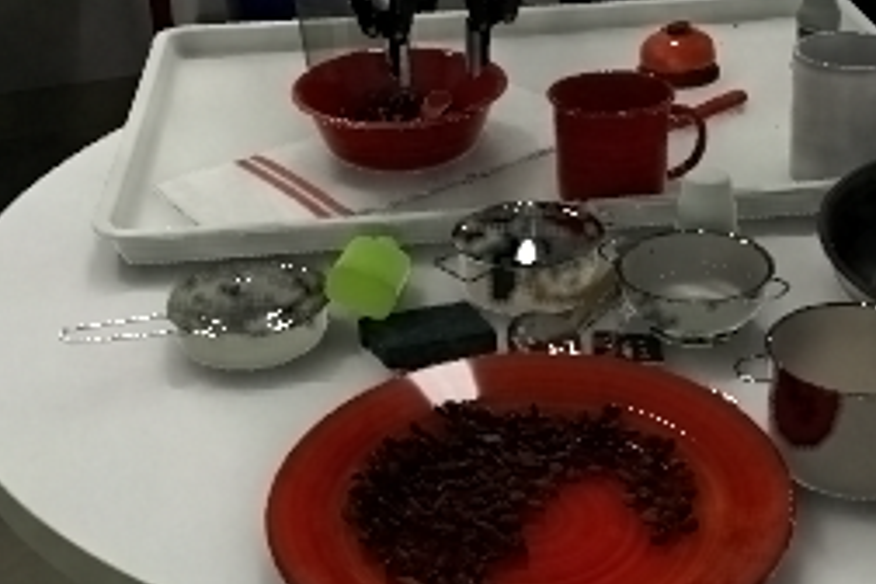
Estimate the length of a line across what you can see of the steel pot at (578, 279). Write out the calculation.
Actual span: about 8.6 cm
Edges: (462, 283), (597, 283)
Span in the image = 597 - 462 = 135 px
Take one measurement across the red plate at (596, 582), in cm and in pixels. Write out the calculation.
Actual span: about 25.6 cm
Edges: (265, 512), (795, 512)
Span in the image = 795 - 265 = 530 px
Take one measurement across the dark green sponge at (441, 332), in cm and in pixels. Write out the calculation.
Actual span: about 7.8 cm
Edges: (362, 347), (489, 324)
Span in the image = sqrt((489 - 362)^2 + (347 - 324)^2) = 129 px
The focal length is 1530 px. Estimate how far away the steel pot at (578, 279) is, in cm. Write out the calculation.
Depth = focal length * actual span / span in the image = 1530 * 8.6 / 135 = 97.5 cm
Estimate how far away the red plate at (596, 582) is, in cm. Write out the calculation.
Depth = focal length * actual span / span in the image = 1530 * 25.6 / 530 = 73.9 cm
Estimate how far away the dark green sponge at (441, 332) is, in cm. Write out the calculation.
Depth = focal length * actual span / span in the image = 1530 * 7.8 / 129 = 92.5 cm
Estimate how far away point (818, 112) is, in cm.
108.2
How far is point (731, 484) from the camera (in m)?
0.765
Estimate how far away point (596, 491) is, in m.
0.785
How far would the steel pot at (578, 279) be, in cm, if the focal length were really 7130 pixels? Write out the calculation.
Depth = focal length * actual span / span in the image = 7130 * 8.6 / 135 = 454.2 cm
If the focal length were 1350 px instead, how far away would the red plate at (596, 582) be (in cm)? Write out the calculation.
Depth = focal length * actual span / span in the image = 1350 * 25.6 / 530 = 65.2 cm
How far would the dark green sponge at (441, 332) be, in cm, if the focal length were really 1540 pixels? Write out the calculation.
Depth = focal length * actual span / span in the image = 1540 * 7.8 / 129 = 93.1 cm
